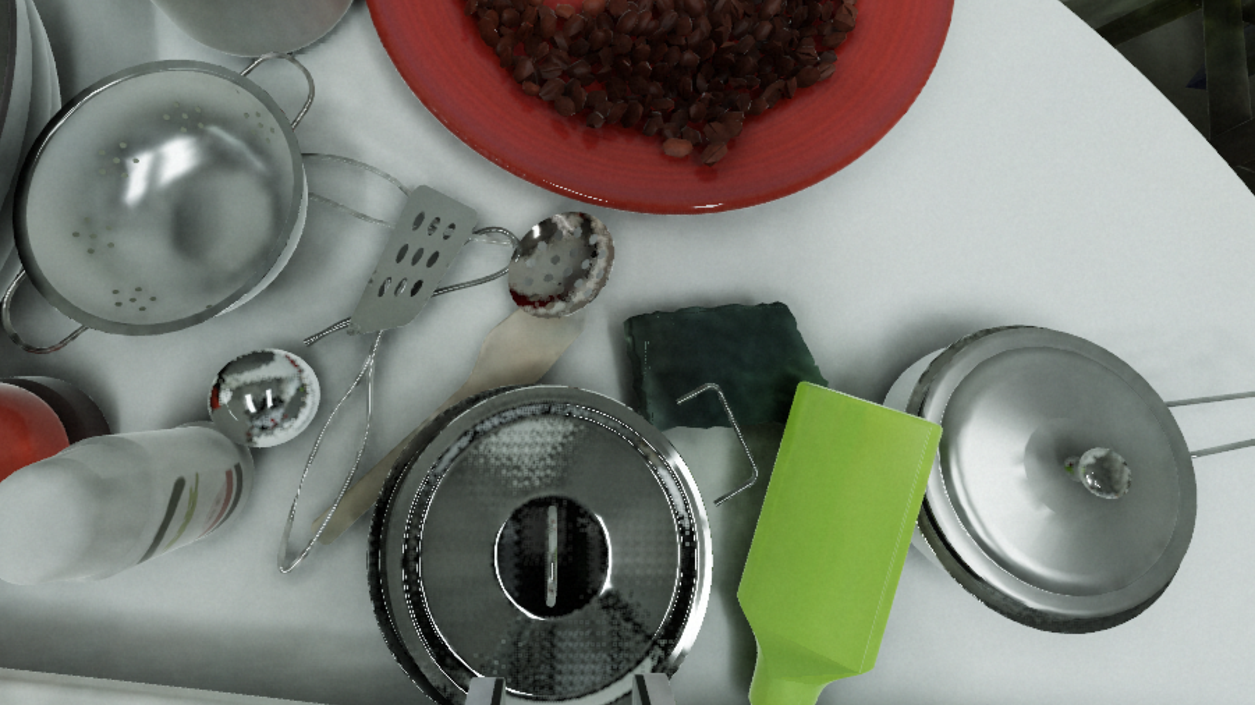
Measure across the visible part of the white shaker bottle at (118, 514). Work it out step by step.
Actual size ≈ 3.9 cm
Edges: (90, 437), (137, 565)
Size in pixels = √((137 − 90)² + (565 − 437)²) = 136 px
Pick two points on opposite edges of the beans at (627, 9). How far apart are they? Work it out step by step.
Actual size ≈ 4.1 cm
Edges: (582, 9), (673, 9)
Size in pixels = 673 − 582 = 91 px
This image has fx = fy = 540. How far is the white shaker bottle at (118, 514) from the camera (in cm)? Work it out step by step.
Depth = focal length × actual size / size in pixels = 540 × 3.9 / 136 = 15.5 cm
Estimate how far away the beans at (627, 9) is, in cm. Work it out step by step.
Depth = focal length × actual size / size in pixels = 540 × 4.1 / 91 = 24.3 cm
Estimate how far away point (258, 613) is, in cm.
19.5
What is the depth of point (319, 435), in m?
0.207
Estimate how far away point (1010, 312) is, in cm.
22.6
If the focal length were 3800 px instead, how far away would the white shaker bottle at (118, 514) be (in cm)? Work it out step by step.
Depth = focal length × actual size / size in pixels = 3800 × 3.9 / 136 = 109.0 cm
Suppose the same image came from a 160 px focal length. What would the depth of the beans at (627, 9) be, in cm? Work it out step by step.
Depth = focal length × actual size / size in pixels = 160 × 4.1 / 91 = 7.2 cm
